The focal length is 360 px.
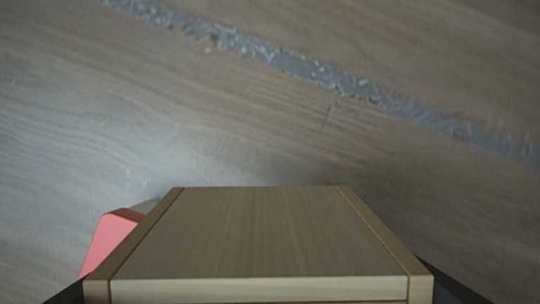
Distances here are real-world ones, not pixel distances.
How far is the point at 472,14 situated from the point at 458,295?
0.944ft

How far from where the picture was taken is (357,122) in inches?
11.57

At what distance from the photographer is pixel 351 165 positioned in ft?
0.962

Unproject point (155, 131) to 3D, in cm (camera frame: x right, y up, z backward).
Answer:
(-9.2, 1.6, -29.2)

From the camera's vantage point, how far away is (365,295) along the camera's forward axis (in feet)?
0.282

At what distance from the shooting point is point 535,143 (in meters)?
0.295

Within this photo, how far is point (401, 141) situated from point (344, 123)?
4.9 cm

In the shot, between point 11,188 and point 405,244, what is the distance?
0.319m

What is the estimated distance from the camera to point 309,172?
0.961 ft

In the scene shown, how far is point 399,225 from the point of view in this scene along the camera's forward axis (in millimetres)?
293

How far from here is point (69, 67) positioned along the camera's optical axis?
292 mm

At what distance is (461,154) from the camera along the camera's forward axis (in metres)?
0.294

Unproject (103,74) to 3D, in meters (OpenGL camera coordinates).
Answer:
(-0.134, 0.062, -0.292)

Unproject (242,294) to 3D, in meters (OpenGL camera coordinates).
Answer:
(-0.007, -0.033, -0.085)

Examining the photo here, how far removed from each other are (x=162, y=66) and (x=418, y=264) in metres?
0.256

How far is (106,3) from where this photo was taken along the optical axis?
0.962 feet

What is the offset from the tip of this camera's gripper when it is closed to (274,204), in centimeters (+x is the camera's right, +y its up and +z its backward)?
(0.4, 1.6, -3.0)

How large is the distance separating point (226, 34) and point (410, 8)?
0.151 metres

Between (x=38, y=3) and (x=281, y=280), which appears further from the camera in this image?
(x=38, y=3)

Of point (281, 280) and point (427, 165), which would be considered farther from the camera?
point (427, 165)

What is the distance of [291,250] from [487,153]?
0.260 metres

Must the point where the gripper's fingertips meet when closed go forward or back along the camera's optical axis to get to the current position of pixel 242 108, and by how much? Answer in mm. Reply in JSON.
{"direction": "forward", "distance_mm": 182}

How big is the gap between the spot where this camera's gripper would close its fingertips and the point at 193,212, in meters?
0.036

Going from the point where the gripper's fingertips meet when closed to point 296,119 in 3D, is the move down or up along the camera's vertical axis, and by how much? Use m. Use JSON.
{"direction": "up", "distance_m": 0.063}

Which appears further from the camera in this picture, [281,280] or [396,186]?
[396,186]
